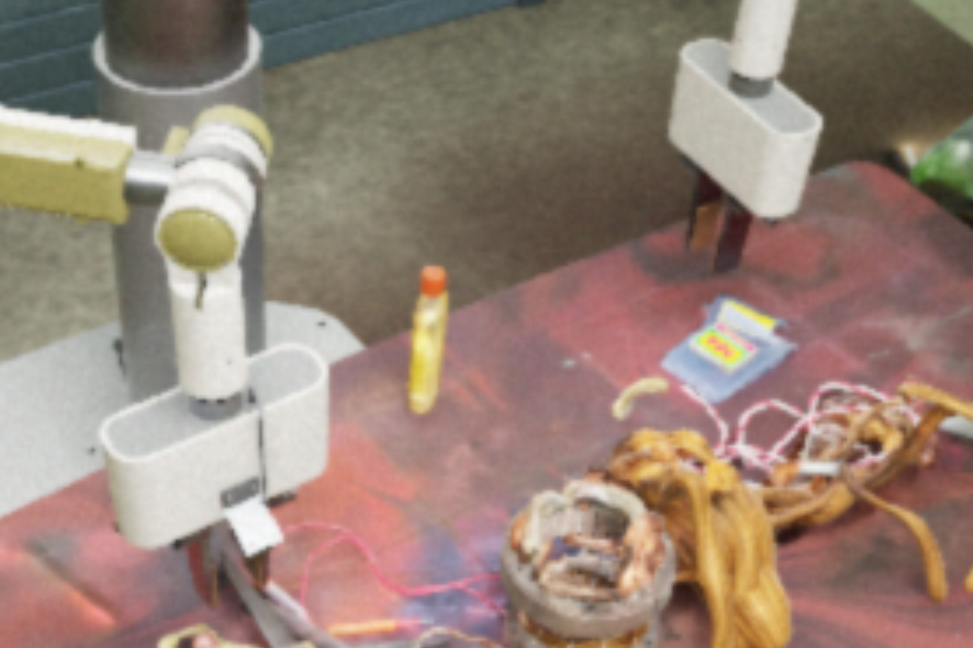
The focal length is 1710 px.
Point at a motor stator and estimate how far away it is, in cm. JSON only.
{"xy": [610, 607], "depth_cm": 125.7}
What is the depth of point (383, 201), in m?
2.977
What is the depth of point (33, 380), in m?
2.148
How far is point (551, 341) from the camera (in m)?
1.628
